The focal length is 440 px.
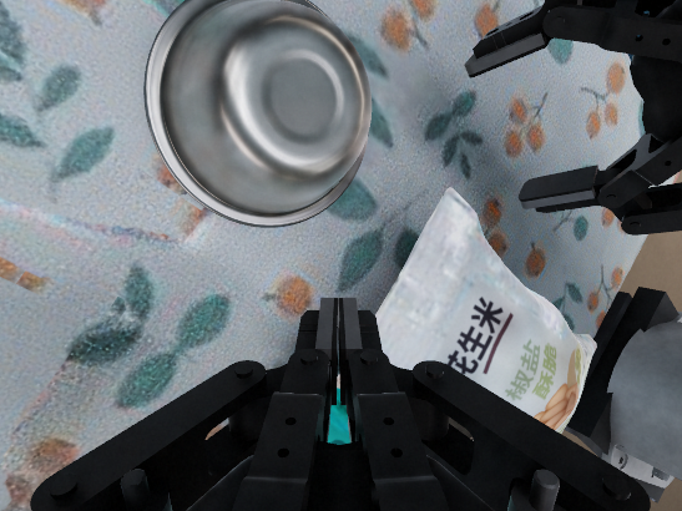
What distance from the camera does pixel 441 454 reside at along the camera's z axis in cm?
12.3

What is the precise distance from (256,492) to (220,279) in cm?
18.0

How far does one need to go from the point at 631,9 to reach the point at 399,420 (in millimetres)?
182

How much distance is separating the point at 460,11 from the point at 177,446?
1.043 ft

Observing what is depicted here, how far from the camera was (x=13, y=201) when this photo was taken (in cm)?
19.8

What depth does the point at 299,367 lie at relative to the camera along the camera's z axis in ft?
0.416

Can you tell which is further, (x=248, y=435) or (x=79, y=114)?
(x=79, y=114)

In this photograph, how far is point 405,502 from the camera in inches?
3.10

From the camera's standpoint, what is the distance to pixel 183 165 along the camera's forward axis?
9.03 inches

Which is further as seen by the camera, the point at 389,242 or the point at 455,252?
the point at 389,242

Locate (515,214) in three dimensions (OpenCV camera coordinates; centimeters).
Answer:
(14.3, -3.3, 36.4)

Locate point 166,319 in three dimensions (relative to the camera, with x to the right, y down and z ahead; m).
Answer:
(-0.094, 0.035, 0.238)

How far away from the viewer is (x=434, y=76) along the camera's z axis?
303mm

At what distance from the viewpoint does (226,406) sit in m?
0.113

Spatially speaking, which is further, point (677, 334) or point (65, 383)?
point (677, 334)

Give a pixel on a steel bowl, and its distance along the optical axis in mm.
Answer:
(284, 90), 207 mm

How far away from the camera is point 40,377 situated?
0.213 metres

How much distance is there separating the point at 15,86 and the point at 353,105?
15.2 cm
